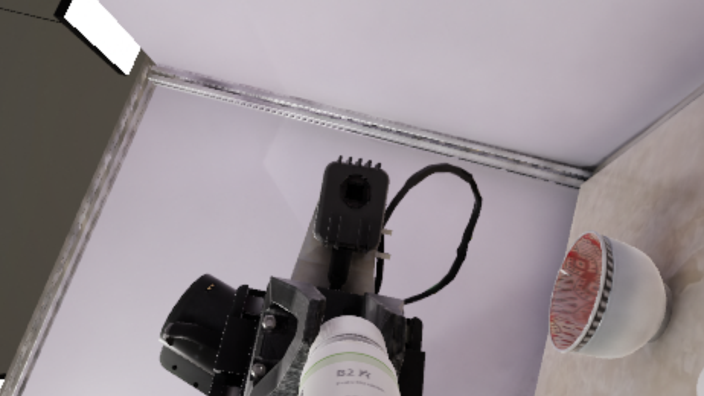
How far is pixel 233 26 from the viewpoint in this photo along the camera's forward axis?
70.1 centimetres

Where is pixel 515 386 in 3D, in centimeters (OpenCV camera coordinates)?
(27.3, 31.4, 72.5)

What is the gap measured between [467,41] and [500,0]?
82 millimetres

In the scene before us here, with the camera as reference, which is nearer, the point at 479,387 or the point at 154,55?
the point at 479,387

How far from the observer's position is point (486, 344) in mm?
747

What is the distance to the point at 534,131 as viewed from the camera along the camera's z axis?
0.722 metres

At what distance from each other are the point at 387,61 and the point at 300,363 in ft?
1.895

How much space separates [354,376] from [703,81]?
22.88 inches

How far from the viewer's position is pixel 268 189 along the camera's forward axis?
0.863 m

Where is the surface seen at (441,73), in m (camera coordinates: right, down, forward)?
(0.128, -0.177, 0.649)

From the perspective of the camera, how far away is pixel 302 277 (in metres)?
0.252

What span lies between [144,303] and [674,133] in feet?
2.806

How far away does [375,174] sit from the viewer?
240 millimetres

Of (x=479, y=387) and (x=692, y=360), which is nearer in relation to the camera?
(x=692, y=360)

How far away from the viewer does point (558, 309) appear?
476 mm

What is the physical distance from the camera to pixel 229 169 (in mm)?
882

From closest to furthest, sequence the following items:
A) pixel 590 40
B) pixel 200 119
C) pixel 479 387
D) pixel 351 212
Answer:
1. pixel 351 212
2. pixel 590 40
3. pixel 479 387
4. pixel 200 119
